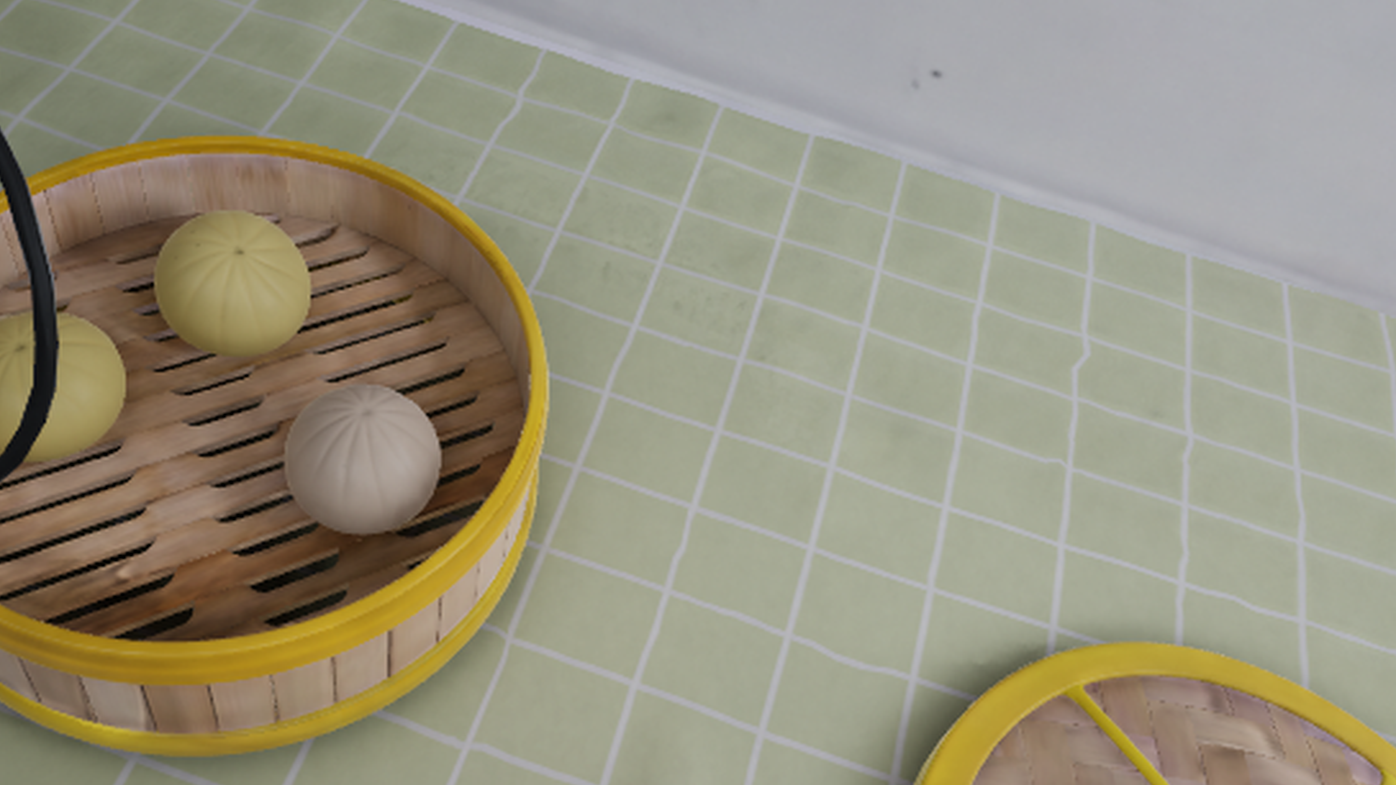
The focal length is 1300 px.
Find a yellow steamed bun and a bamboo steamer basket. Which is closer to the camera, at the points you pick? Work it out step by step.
Yellow steamed bun: pixel (224, 286), depth ≈ 44.9 cm
Bamboo steamer basket: pixel (127, 686), depth ≈ 37.2 cm
Depths: 37.2 < 44.9
Closer: bamboo steamer basket
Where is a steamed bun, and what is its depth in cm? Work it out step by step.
Pixel: (393, 470)
Edges: (285, 459), (440, 459)
Span in pixels = 440 - 285 = 155 px
Physical span ≈ 5.0 cm
Depth = focal length * physical span / span in pixels = 1300 * 5.0 / 155 = 41.9 cm
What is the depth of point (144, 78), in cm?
59.7
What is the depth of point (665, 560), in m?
0.479
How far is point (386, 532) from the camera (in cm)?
43.8
